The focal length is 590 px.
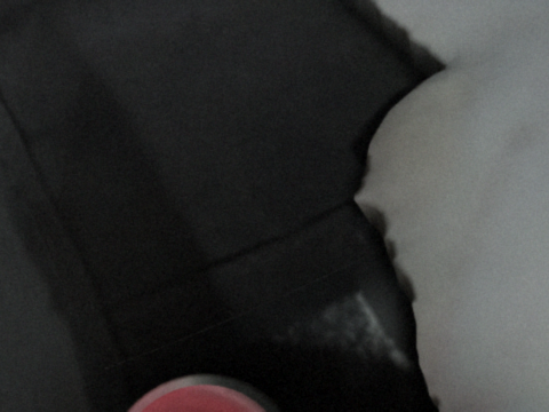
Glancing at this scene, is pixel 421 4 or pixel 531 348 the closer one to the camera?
pixel 531 348

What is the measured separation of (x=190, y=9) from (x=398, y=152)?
9.1 centimetres

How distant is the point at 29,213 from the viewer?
186 millimetres

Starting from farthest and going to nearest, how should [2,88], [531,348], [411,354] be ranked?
[2,88], [411,354], [531,348]

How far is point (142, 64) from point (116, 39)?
0.013 metres

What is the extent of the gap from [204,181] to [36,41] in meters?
0.075

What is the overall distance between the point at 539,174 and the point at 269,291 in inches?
3.18

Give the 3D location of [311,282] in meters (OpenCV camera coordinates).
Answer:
(0.011, 0.023, 0.176)

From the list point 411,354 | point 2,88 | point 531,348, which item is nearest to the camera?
point 531,348

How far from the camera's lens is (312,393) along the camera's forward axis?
168 mm

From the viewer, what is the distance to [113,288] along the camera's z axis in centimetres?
17.4

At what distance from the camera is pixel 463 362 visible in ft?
0.490

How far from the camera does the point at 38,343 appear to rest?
174 millimetres

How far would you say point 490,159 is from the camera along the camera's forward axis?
6.21 inches

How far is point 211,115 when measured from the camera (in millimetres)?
190

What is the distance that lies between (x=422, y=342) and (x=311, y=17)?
11.3cm

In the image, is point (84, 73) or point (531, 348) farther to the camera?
point (84, 73)

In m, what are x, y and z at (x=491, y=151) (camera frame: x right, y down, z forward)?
(0.058, -0.015, 0.158)

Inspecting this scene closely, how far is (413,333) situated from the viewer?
172 millimetres

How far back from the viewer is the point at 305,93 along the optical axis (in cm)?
19.2

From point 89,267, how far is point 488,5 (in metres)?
0.140

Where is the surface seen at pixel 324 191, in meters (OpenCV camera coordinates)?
(0.015, -0.004, 0.183)

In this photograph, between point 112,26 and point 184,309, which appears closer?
point 184,309
